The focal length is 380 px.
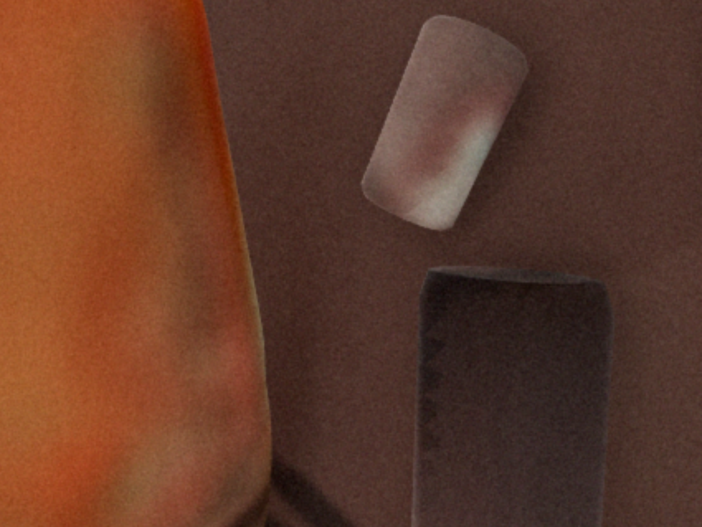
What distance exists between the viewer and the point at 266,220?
0.148 metres

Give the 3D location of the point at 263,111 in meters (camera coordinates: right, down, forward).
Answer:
(-0.030, -0.056, 0.147)

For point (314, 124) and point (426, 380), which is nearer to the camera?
point (426, 380)

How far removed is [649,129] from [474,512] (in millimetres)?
76

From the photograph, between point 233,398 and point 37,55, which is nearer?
point 37,55

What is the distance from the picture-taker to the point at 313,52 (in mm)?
128

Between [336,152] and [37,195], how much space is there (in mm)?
75

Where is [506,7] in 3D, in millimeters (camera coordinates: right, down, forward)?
(37, -59, 84)

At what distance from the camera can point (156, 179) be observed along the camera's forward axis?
0.079m

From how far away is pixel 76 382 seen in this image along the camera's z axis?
0.256 ft

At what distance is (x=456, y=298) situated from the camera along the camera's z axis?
0.060 metres

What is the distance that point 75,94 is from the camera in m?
0.069

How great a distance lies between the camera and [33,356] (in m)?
0.074

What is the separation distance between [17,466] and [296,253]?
0.083 m

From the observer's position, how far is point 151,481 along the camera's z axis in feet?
0.302

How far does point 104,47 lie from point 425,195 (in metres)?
0.061

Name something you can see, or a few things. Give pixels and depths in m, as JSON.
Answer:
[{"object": "short pale cylinder", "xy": [458, 132], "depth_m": 0.072}, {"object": "grey-brown cylinder", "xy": [516, 471], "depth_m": 0.055}]

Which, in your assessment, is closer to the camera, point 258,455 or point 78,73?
point 78,73
